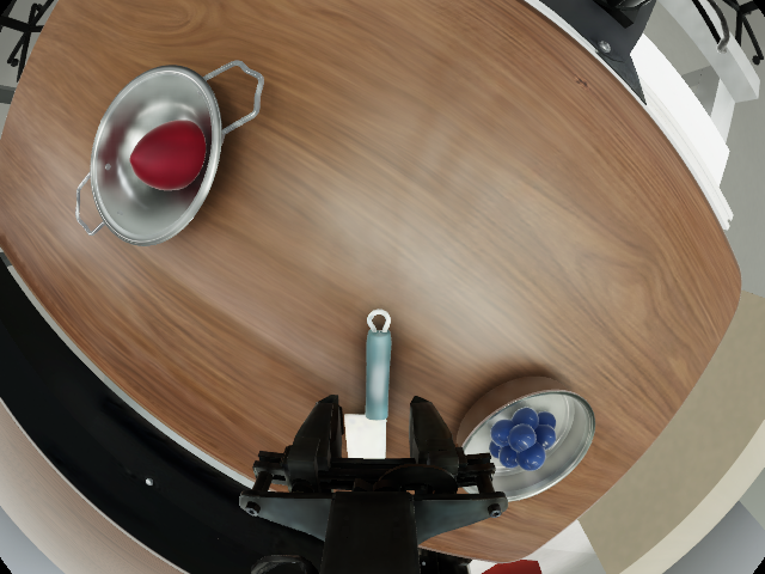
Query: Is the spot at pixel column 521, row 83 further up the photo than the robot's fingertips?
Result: Yes.
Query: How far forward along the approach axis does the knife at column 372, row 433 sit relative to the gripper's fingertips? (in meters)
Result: 0.026 m.
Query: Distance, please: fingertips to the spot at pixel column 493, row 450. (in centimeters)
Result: 9.3 cm.
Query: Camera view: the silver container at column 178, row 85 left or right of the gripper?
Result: Left.
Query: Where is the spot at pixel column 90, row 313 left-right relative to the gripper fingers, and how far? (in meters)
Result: Left 0.230 m.
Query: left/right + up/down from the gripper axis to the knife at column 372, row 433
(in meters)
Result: Left 0.003 m / down 0.034 m.
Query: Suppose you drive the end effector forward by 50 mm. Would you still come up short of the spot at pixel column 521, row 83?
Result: No.
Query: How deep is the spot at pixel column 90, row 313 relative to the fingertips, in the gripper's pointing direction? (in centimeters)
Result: 3.4 cm.
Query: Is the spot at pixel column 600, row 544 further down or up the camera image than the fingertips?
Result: Down.
